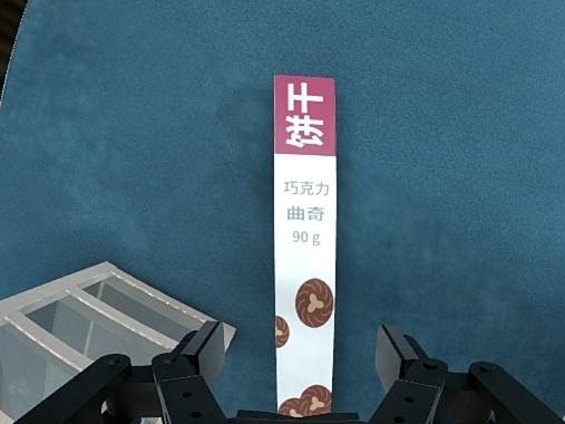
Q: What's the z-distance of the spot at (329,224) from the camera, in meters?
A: Roughly 0.229 meters from the viewpoint.
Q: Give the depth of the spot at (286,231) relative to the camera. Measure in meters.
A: That's 0.228 meters.
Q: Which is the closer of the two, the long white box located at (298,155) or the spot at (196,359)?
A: The spot at (196,359), I think.
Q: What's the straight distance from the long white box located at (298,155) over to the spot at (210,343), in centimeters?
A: It's about 14.0 centimeters.
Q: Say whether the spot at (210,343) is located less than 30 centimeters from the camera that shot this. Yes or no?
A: yes
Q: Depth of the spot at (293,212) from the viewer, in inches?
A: Approximately 9.0 inches.
